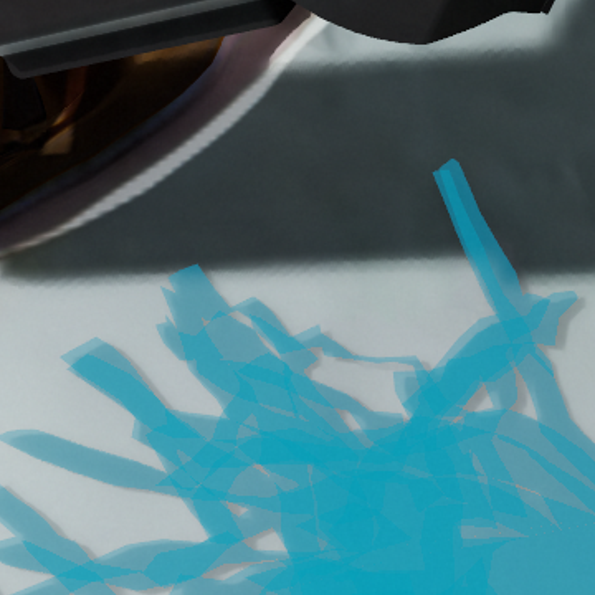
Find the depth of the surface at (111, 83).
roughly 72.2 centimeters
Please tell me whether the surface at (156, 47) or the surface at (76, 131) is farther from the camera.
the surface at (76, 131)
What's the depth of the surface at (32, 88) in this frame?
roughly 69.5 centimeters
How far into the scene is the surface at (194, 38), counting from the camera?
roughly 44.6 centimeters
What's the distance to the surface at (91, 5) from the camera position?
roughly 43.5 centimeters
